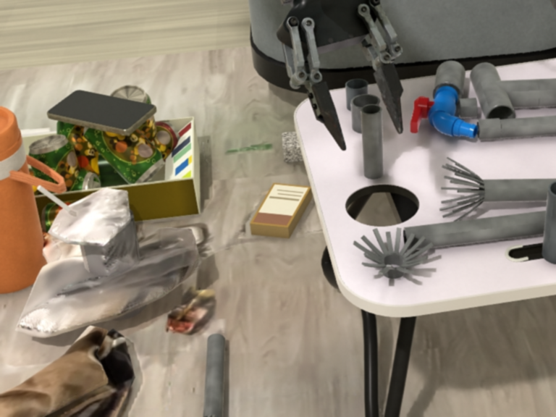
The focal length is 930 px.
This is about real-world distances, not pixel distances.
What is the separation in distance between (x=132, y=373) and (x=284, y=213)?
1.140 ft

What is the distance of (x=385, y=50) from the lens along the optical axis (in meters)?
0.825

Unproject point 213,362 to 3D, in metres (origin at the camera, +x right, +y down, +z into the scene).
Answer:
(-0.075, 0.179, 1.080)

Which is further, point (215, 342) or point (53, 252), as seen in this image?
point (53, 252)

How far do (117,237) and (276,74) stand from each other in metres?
0.506

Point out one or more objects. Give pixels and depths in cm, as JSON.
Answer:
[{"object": "blue tap", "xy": [448, 122], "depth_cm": 100.6}, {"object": "rectangular box", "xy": [275, 210], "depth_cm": 131.9}, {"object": "gray fringed cylinder", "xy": [526, 191], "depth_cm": 88.6}, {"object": "clear bag", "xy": [74, 287], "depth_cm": 113.9}, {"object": "plain short gray pipe", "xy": [370, 111], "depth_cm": 94.4}]

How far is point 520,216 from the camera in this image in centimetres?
86.0

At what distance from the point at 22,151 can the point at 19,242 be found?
0.122 m

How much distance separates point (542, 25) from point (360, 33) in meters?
0.716

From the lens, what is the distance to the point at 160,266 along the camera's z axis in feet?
3.801

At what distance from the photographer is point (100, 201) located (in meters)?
1.127

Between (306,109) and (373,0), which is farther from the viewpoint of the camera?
(306,109)

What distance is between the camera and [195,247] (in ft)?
3.918

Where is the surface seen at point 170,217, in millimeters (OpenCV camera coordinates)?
(-157, 13, 1361)

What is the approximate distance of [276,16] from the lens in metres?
1.451

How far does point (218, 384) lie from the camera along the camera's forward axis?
1052 mm

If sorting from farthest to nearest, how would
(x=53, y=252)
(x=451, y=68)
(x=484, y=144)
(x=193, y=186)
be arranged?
(x=193, y=186) → (x=53, y=252) → (x=451, y=68) → (x=484, y=144)

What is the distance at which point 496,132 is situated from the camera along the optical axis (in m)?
0.998
